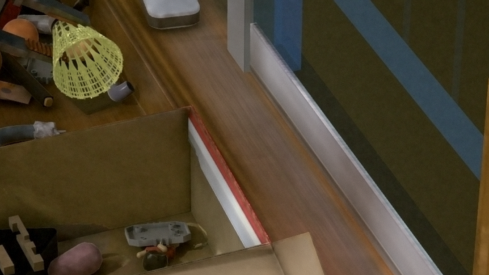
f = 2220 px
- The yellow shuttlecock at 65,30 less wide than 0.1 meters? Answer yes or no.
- yes
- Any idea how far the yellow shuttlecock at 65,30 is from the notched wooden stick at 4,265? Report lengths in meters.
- roughly 0.21 meters
